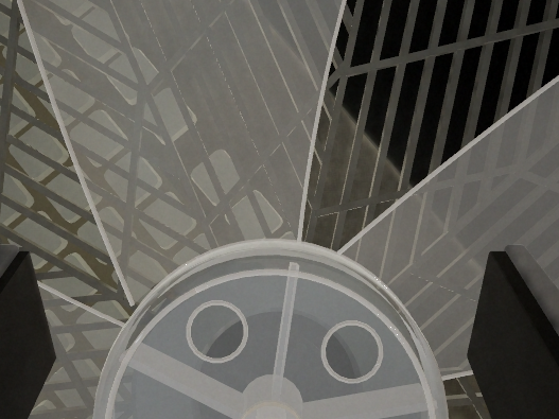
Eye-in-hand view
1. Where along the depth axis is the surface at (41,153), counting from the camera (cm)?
approx. 18.6 cm
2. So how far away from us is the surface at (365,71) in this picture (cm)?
approx. 18.7 cm
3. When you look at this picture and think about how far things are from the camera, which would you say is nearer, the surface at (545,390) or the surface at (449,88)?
the surface at (545,390)
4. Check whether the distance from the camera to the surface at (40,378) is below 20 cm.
yep
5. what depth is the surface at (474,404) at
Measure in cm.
approx. 18.1 cm
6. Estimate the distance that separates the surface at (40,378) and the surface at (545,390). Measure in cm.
approx. 9.5 cm
